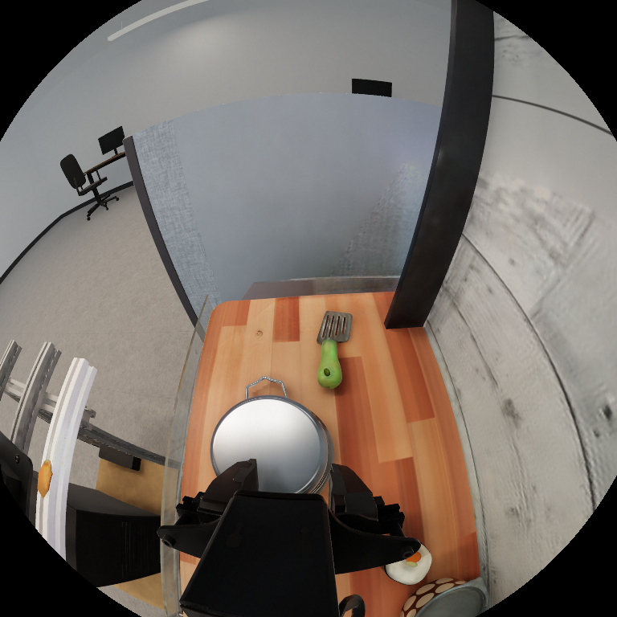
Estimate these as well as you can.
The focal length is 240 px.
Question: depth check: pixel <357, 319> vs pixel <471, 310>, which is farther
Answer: pixel <357, 319>

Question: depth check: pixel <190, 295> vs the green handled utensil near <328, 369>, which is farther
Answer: pixel <190, 295>

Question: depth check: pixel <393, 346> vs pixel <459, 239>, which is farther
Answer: pixel <393, 346>

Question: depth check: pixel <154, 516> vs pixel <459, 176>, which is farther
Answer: pixel <154, 516>

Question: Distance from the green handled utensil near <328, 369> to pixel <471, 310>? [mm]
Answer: approximately 125 millimeters

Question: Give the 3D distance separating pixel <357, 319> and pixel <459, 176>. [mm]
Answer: approximately 177 millimeters

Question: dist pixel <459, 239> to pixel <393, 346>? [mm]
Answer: approximately 123 millimeters

